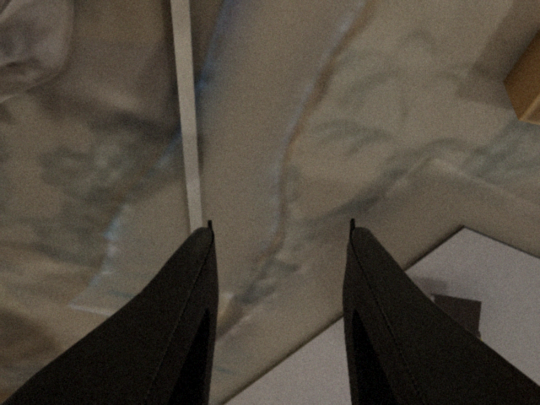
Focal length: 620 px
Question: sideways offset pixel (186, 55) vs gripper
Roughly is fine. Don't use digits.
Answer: Left: two centimetres.

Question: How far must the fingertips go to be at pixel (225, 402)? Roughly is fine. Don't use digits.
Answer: Twenty centimetres.

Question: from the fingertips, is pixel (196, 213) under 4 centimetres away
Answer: No.

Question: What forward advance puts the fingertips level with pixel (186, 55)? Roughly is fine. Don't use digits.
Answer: Four centimetres.

